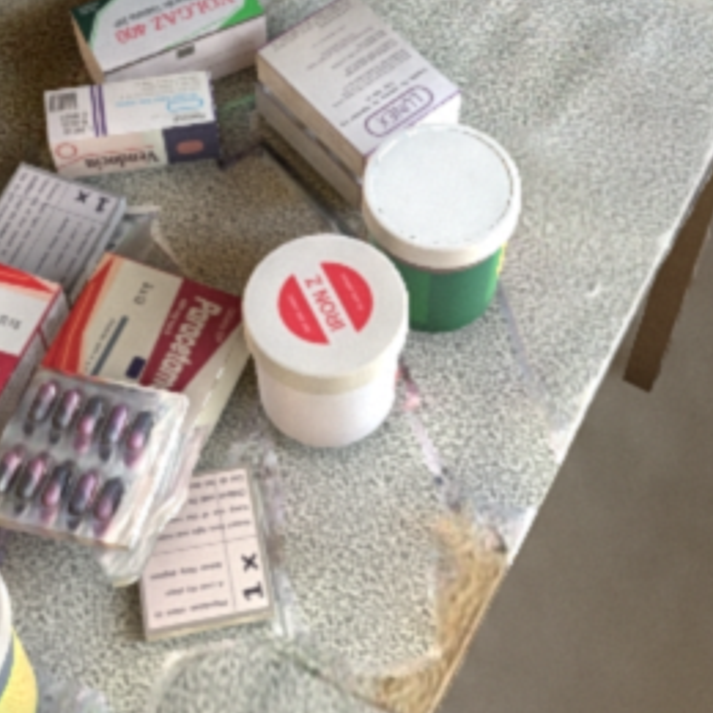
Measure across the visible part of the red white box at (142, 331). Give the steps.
Physical size ~ 9.6 cm
Endpoints: (77, 299), (238, 379)
Size in pixels = sqrt((238 - 77)**2 + (379 - 299)**2) = 180 px
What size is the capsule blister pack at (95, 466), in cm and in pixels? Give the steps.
Physical size ~ 9.9 cm
Endpoints: (5, 425), (180, 505)
Size in pixels = sqrt((180 - 5)**2 + (505 - 425)**2) = 192 px
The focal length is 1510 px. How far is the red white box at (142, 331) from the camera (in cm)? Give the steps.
Depth = focal length * physical size / size in pixels = 1510 * 9.6 / 180 = 80.5 cm
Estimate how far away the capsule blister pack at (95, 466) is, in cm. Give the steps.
Depth = focal length * physical size / size in pixels = 1510 * 9.9 / 192 = 77.9 cm
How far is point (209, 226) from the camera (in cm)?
87.7
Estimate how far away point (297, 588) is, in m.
0.76
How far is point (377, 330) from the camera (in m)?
0.73
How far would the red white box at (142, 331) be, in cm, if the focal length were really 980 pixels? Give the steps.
Depth = focal length * physical size / size in pixels = 980 * 9.6 / 180 = 52.3 cm
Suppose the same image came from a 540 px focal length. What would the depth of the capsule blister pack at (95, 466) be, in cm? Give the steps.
Depth = focal length * physical size / size in pixels = 540 * 9.9 / 192 = 27.8 cm
